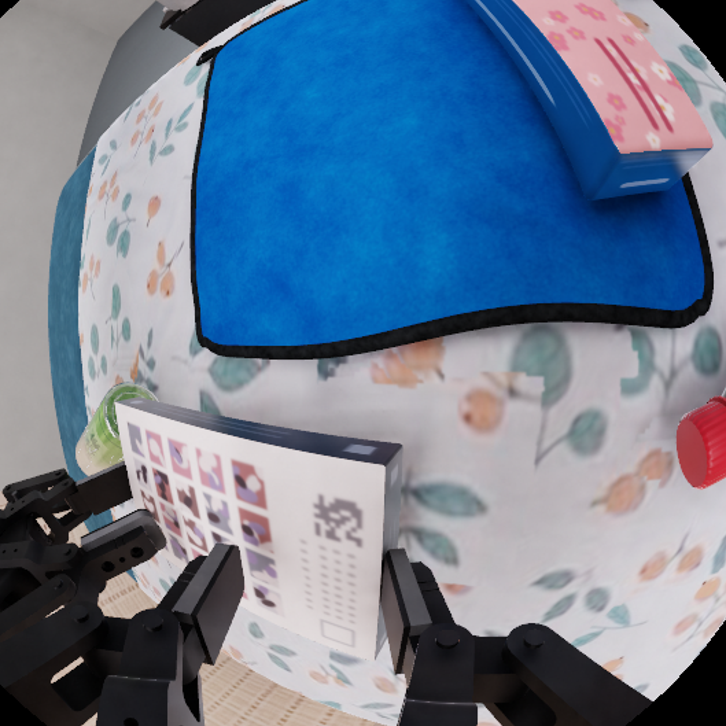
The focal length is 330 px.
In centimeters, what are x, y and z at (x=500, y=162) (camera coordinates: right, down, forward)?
(6.4, -8.8, 11.8)

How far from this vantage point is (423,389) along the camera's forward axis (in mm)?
151

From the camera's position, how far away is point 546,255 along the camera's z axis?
11.8 cm

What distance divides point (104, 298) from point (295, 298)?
26.7 centimetres

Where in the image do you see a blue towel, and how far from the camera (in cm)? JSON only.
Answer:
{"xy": [430, 143], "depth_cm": 12.9}

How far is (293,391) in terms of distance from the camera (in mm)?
180

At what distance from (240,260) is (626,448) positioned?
229 mm

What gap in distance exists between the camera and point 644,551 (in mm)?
109

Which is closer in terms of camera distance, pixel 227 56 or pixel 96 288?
pixel 227 56

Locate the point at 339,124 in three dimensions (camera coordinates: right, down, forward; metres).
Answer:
(-0.010, -0.130, 0.144)

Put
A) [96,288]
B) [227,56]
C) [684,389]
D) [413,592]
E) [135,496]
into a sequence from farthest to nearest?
1. [96,288]
2. [227,56]
3. [135,496]
4. [684,389]
5. [413,592]

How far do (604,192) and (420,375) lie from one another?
0.117 meters

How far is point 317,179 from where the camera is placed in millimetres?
152

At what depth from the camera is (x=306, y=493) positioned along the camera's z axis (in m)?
0.092

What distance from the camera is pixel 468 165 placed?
0.407 feet

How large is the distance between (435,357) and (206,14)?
0.527 m

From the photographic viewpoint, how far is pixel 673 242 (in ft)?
0.300

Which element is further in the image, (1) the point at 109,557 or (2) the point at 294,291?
(2) the point at 294,291
